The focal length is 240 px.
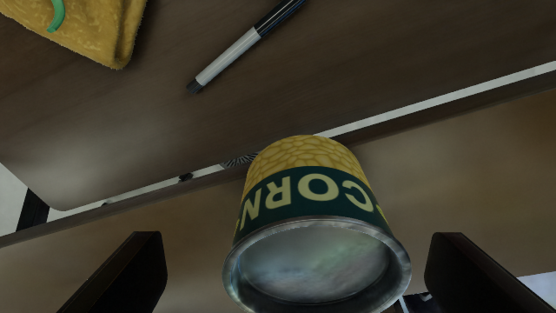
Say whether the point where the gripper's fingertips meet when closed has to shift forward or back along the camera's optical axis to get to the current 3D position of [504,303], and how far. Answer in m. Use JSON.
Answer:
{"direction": "back", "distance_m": 0.039}

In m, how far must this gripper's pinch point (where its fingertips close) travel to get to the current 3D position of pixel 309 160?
0.03

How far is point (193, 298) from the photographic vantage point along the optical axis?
0.20 m

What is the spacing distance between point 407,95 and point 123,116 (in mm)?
289

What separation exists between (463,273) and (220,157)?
0.24 meters

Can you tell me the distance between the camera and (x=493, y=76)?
224mm

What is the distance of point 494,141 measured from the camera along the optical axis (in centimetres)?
11.7

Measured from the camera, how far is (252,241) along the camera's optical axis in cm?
7.4

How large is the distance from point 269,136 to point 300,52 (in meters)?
0.09

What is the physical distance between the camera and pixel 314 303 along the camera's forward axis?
10.8 centimetres

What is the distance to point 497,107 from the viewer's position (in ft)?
0.35

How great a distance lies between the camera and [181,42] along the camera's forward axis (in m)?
0.22

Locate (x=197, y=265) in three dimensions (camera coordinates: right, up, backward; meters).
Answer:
(-0.058, -0.079, -0.175)

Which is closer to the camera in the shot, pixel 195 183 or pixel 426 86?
pixel 195 183

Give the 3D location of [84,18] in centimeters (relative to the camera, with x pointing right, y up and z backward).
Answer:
(-14.9, 10.6, -18.6)

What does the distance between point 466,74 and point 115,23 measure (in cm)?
30.4

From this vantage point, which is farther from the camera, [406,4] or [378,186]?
[406,4]

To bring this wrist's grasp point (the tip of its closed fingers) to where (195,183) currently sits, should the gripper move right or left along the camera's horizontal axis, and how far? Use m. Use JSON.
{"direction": "left", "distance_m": 0.055}

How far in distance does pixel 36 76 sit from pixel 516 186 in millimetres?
391

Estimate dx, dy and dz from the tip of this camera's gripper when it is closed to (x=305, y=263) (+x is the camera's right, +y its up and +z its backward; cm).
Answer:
(0.5, -1.3, -0.1)

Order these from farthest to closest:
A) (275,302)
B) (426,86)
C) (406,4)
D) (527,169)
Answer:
(426,86) > (406,4) > (527,169) > (275,302)

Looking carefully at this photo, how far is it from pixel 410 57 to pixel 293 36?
0.11 metres

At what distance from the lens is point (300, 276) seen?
0.10 meters

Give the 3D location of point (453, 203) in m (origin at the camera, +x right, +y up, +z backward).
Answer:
(0.101, -0.027, -0.139)

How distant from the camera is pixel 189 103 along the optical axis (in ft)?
0.81

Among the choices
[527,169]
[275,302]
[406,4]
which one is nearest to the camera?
[275,302]

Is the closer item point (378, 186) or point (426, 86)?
point (378, 186)
